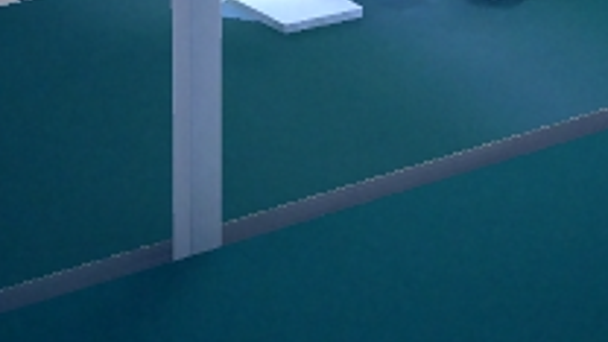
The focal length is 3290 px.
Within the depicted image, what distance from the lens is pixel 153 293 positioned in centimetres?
359.0

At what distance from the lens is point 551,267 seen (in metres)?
3.647

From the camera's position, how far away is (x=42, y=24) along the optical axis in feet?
13.625

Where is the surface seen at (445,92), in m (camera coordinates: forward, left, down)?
(4.008, -0.173, -0.096)

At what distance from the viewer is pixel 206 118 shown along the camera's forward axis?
3.591m

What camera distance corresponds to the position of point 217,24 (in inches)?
139.54

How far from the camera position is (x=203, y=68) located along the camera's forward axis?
11.678 feet

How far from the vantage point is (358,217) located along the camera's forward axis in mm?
3738

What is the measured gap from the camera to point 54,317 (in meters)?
3.546

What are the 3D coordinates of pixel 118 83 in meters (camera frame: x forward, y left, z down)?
(4.018, 0.226, -0.107)

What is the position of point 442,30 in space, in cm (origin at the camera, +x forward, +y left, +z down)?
(415.3, -17.5, -17.7)

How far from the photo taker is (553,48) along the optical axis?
4.114 metres
